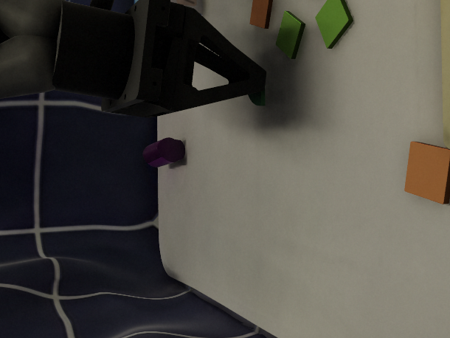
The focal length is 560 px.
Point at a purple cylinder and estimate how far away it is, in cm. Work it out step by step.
Pixel: (153, 156)
Edges: (160, 140), (168, 163)
Size in the image = sqrt((168 - 160)**2 + (163 - 140)**2) = 24 px
Actual size ~ 2.6 cm
Depth = focal length * actual size / size in the image = 560 * 2.6 / 24 = 60.7 cm
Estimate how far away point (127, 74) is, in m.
0.353
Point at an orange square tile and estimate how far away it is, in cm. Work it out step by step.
Pixel: (432, 174)
Edges: (426, 198), (433, 145)
Size in the image = sqrt((433 - 426)**2 + (198 - 145)**2) = 53 px
Actual size ~ 2.6 cm
Depth = focal length * actual size / size in the image = 560 * 2.6 / 53 = 27.5 cm
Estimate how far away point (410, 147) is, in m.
0.286
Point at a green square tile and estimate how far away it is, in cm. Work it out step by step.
Pixel: (289, 25)
Edges: (285, 53), (295, 16)
Size in the image = sqrt((295 - 285)**2 + (53 - 16)**2) = 38 px
Actual size ~ 2.6 cm
Depth = focal length * actual size / size in the image = 560 * 2.6 / 38 = 38.3 cm
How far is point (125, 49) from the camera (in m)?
0.348
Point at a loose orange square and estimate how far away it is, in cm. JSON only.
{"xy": [262, 17], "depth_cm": 42.9}
